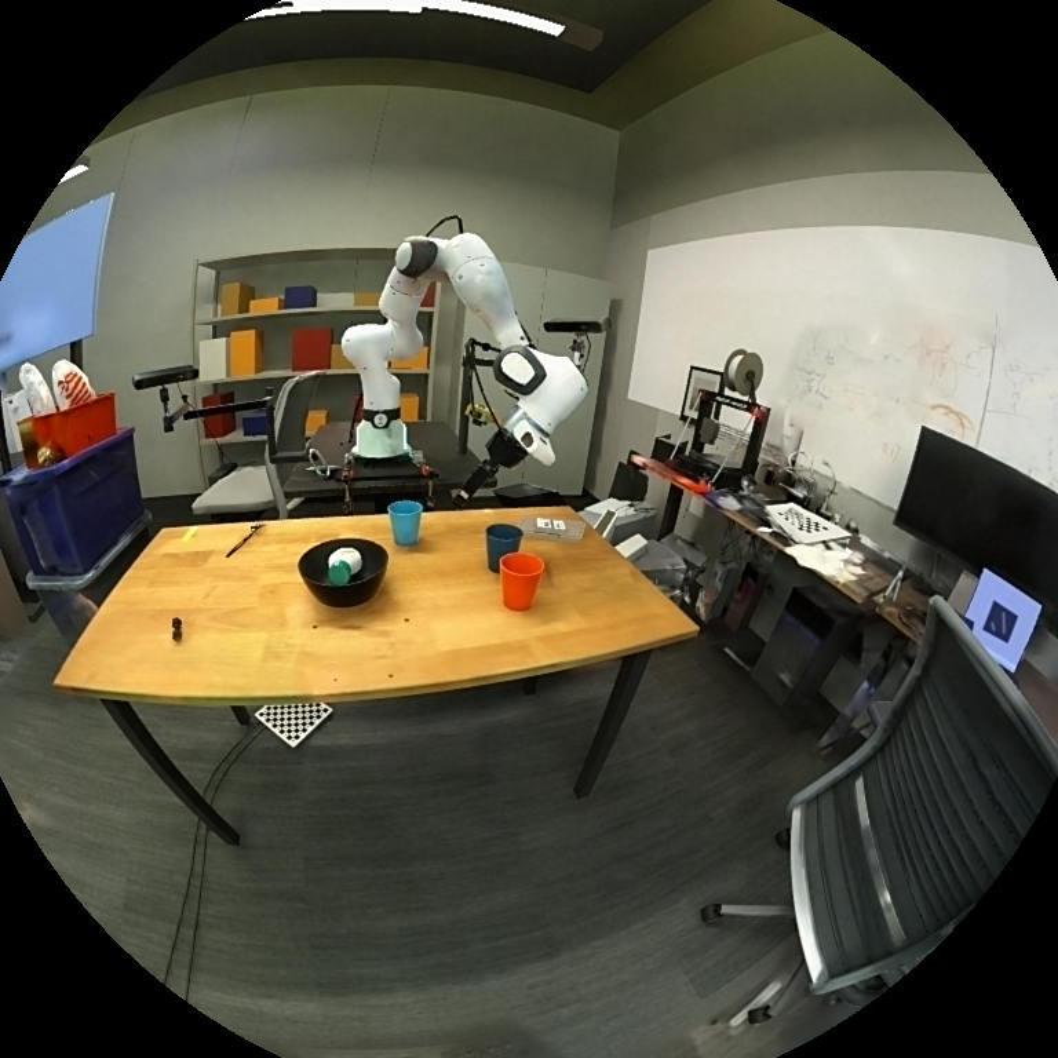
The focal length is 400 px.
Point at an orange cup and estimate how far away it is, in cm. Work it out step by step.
Position in the image: (524, 582)
Opposite edges: (522, 552), (522, 611)
Apparent span = 611 − 552 = 59 px
Physical span ≈ 10.7 cm
Depth = focal length × physical span ÷ apparent span = 400 × 10.7 ÷ 59 = 72.5 cm
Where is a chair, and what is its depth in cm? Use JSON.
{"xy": [858, 813], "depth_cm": 43.5}
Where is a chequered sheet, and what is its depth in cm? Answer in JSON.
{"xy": [830, 535], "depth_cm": 107.9}
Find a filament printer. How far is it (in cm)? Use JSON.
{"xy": [706, 466], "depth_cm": 164.0}
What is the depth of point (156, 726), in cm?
89.2
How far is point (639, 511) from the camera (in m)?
2.113
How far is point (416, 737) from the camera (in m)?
1.194
